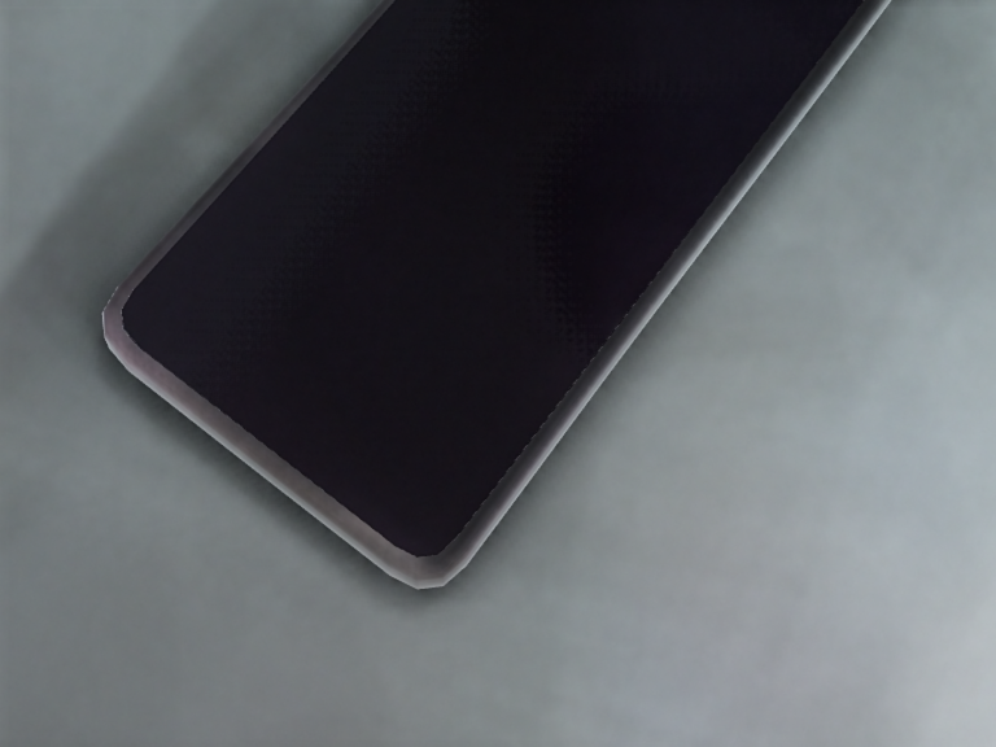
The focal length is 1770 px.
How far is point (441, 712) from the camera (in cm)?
28.1
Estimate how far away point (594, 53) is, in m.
0.315
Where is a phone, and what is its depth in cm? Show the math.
Location: (444, 156)
Edge pixels: (331, 55), (661, 303)
Size in the image = sqrt((661 - 331)^2 + (303 - 55)^2) = 413 px
True size ≈ 7.2 cm
Depth = focal length * true size / size in the image = 1770 * 7.2 / 413 = 30.9 cm
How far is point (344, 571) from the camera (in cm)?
28.7
